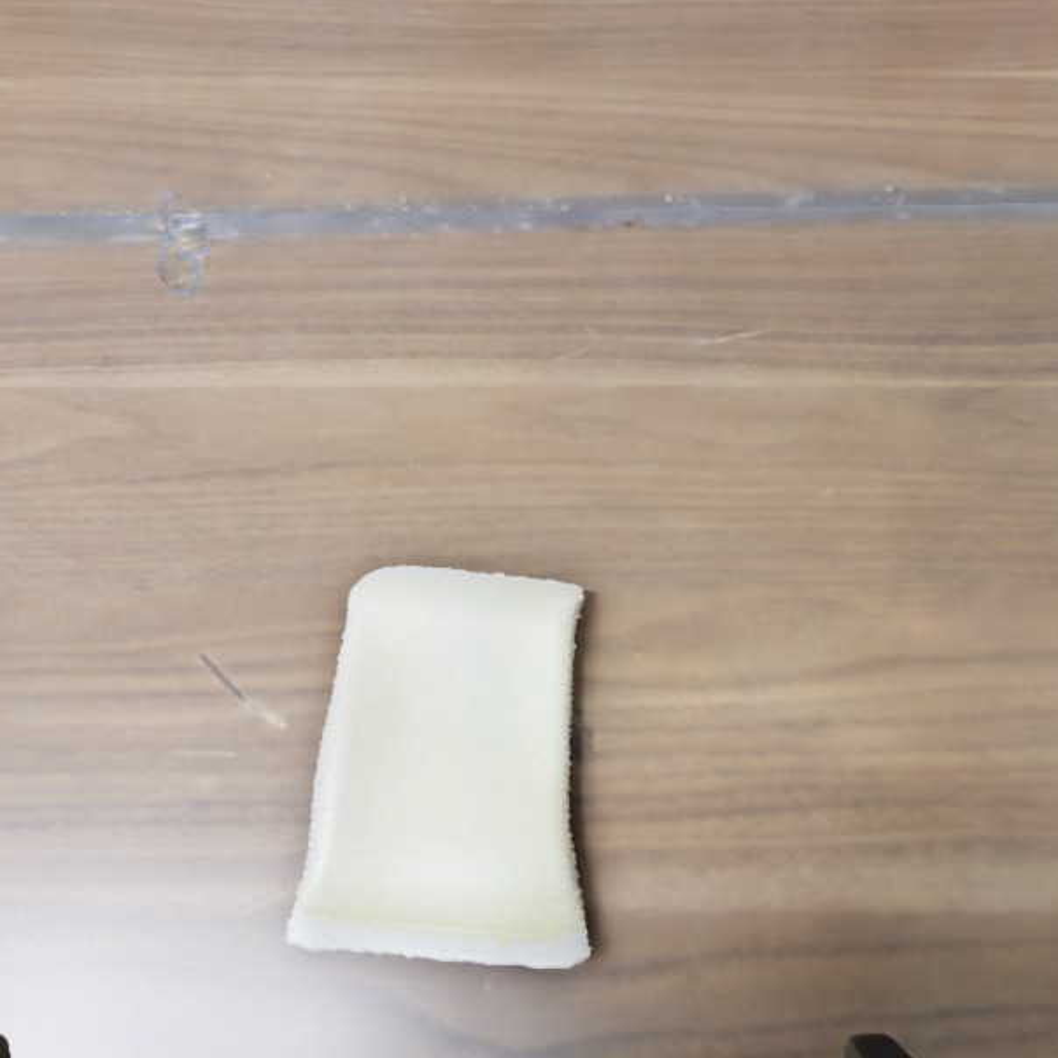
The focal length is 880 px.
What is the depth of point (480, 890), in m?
0.239
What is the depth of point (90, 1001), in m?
0.240
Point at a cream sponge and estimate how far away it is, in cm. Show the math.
Position in the image: (437, 734)
Edges: (318, 754), (568, 774)
Span in pixels = √((568 − 318)² + (774 − 754)²) = 251 px
True span ≈ 7.2 cm
Depth = focal length × true span ÷ span in pixels = 880 × 7.2 ÷ 251 = 25.2 cm
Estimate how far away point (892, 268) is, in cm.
36.3
